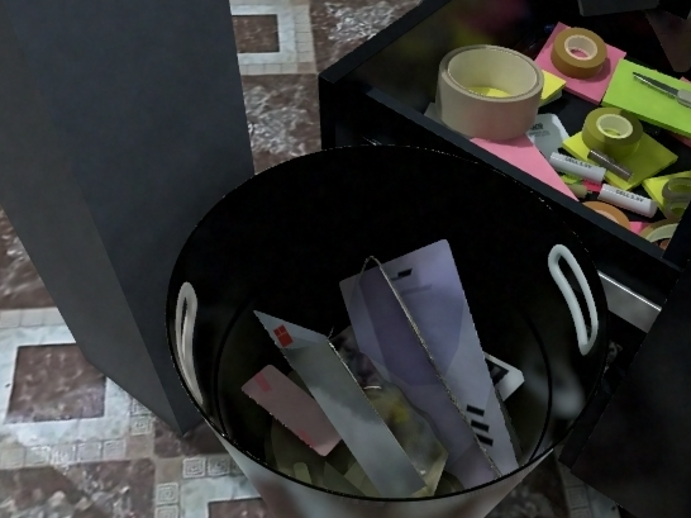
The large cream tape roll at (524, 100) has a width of 8.9 cm.
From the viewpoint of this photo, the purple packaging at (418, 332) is 56.9 cm away.
